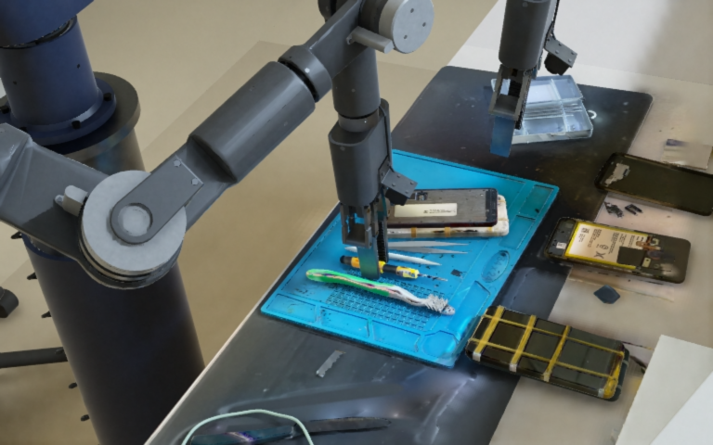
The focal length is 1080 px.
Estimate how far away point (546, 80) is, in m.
1.529
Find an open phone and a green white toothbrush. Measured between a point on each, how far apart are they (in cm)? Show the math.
Open phone: at (594, 243), depth ~ 124.5 cm
Green white toothbrush: at (383, 286), depth ~ 120.3 cm
Gap across the image ~ 25.0 cm
Depth gap = 124.5 - 120.3 = 4.2 cm
Distance = sqrt(gap across the image**2 + depth gap**2) = sqrt(25.0**2 + 4.2**2) = 25.4 cm
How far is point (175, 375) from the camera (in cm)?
146.4
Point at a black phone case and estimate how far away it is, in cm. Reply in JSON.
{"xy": [670, 185], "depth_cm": 132.4}
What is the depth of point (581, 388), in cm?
106.5
